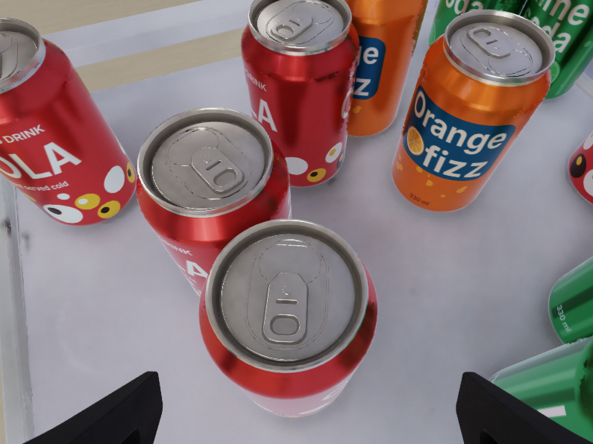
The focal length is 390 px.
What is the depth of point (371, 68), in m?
0.248
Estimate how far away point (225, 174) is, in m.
0.156
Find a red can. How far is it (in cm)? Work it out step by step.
Position in the image: (287, 290)
Opposite edges: (237, 386), (338, 235)
Apparent size = √((338 - 237)² + (386 - 235)²) = 182 px
Actual size ≈ 6.1 cm
Distance = focal length · actual size / apparent size = 390 · 6.1 / 182 = 13.1 cm
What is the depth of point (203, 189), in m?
0.153
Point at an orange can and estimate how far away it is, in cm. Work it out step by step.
Position in the image: (445, 135)
Opposite edges: (419, 75), (514, 141)
Apparent size = √((514 - 419)² + (141 - 75)²) = 116 px
Actual size ≈ 6.4 cm
Distance = focal length · actual size / apparent size = 390 · 6.4 / 116 = 21.5 cm
